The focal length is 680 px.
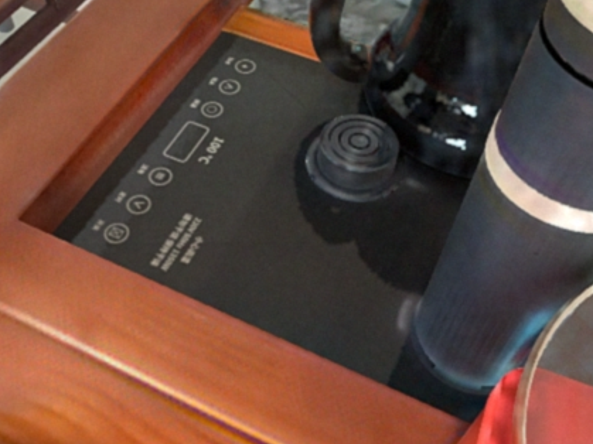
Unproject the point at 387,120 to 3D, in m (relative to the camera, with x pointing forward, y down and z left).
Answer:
(0.398, -0.058, -0.051)

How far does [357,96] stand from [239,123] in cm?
7.7

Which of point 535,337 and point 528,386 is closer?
point 528,386

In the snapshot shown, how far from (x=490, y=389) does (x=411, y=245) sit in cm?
8.6

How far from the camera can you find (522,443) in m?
0.197

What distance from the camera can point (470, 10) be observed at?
339 mm

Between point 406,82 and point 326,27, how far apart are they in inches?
2.19

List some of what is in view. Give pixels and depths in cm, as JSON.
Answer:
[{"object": "round black knob", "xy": [364, 166], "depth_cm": 37.2}]

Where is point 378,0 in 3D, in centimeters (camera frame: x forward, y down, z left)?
(49.8, -15.8, -5.8)

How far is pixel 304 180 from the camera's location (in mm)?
388

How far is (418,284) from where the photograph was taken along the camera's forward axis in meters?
0.350

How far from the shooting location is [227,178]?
0.385m

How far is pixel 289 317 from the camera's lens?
33.3 cm

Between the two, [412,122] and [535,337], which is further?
[412,122]

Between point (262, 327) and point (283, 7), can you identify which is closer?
point (262, 327)

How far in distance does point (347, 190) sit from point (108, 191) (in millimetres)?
133

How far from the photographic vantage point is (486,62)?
35.3 cm

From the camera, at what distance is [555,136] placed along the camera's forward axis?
0.200 meters
